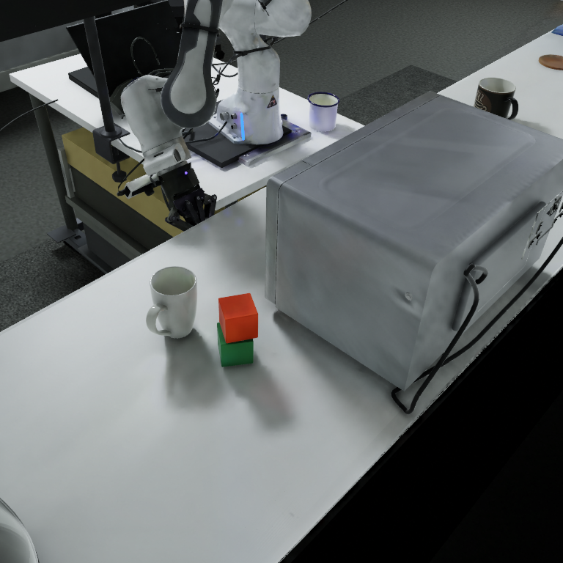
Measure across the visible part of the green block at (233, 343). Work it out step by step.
Physical size ≈ 5.8 cm
Edge pixels: (217, 345), (253, 342)
Size in pixels = √((253 − 217)² + (345 − 342)²) = 36 px
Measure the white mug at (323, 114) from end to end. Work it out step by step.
Physical size ≈ 11.9 cm
Edge pixels: (323, 92), (323, 131)
Size in pixels = 131 − 92 = 39 px
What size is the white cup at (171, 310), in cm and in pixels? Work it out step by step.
Physical size ≈ 11.0 cm
Edge pixels: (169, 336), (176, 266)
Size in pixels = √((176 − 169)² + (336 − 266)²) = 70 px
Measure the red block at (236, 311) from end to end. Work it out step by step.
Physical size ≈ 6.8 cm
Edge pixels: (234, 295), (242, 340)
Size in pixels = √((242 − 234)² + (340 − 295)²) = 46 px
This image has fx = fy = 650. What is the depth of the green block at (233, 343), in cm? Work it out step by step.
Distance = focal length × physical size / size in pixels = 650 × 5.8 / 36 = 104.7 cm
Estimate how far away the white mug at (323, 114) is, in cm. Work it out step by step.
Distance = focal length × physical size / size in pixels = 650 × 11.9 / 39 = 198.3 cm
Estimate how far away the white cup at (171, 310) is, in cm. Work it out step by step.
Distance = focal length × physical size / size in pixels = 650 × 11.0 / 70 = 102.1 cm
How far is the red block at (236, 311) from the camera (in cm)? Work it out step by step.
Distance = focal length × physical size / size in pixels = 650 × 6.8 / 46 = 96.1 cm
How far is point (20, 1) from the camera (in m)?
0.230
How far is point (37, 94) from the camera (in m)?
2.024
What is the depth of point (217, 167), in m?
1.714
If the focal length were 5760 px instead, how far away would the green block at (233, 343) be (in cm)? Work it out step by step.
Distance = focal length × physical size / size in pixels = 5760 × 5.8 / 36 = 928.0 cm
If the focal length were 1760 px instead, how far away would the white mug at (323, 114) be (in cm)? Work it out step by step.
Distance = focal length × physical size / size in pixels = 1760 × 11.9 / 39 = 537.0 cm
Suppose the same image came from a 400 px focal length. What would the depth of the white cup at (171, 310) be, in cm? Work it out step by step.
Distance = focal length × physical size / size in pixels = 400 × 11.0 / 70 = 62.9 cm
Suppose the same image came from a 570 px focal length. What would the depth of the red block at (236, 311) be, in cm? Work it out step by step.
Distance = focal length × physical size / size in pixels = 570 × 6.8 / 46 = 84.3 cm
